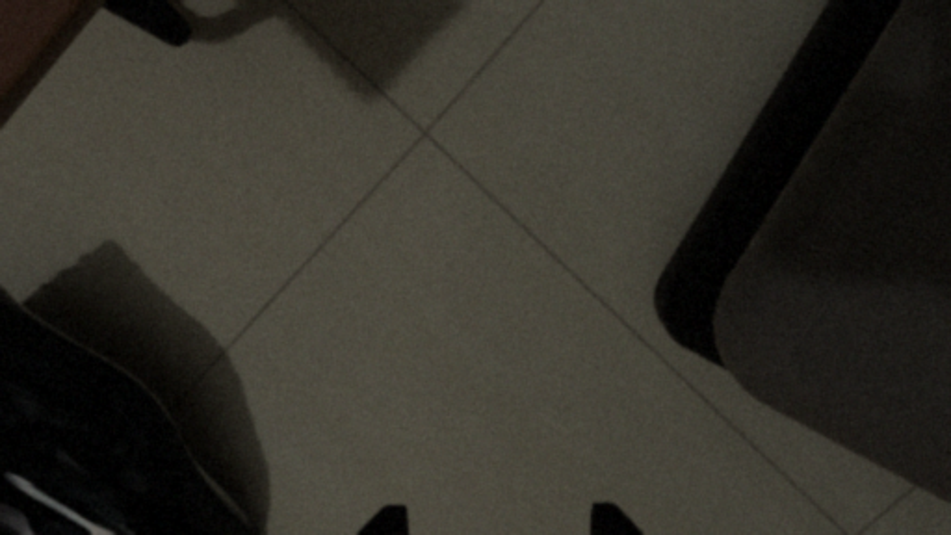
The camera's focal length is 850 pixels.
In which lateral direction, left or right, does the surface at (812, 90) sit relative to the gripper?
right
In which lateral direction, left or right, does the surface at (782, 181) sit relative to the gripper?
right
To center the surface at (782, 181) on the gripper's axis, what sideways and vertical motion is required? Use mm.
right: 143 millimeters, down: 52 millimeters
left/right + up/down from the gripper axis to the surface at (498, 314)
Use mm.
right: 1 millimeter / down: 172 millimeters
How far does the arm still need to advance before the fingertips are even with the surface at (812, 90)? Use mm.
339 millimeters
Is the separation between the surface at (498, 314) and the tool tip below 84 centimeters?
yep
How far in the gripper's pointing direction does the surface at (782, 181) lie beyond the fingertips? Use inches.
12.8 inches
